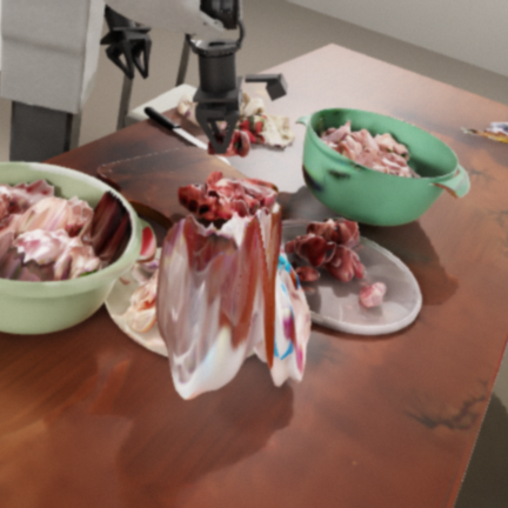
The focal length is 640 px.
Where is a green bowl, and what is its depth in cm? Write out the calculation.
Location: (394, 204)
Edges: (303, 151), (467, 192)
Span in pixels = √((467 - 303)² + (192 - 151)²) = 169 px
Physical span ≈ 28.6 cm
Depth = focal length · physical span / span in pixels = 640 · 28.6 / 169 = 108.3 cm
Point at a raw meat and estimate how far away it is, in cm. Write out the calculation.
Location: (69, 218)
Edges: (8, 219), (92, 216)
Span in pixels = √((92 - 8)² + (219 - 216)²) = 84 px
Physical span ≈ 11.0 cm
Depth = focal length · physical span / span in pixels = 640 · 11.0 / 84 = 83.8 cm
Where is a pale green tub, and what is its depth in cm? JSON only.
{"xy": [87, 298], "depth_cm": 77.0}
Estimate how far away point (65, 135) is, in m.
1.28
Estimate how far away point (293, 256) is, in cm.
103.8
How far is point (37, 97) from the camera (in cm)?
122.2
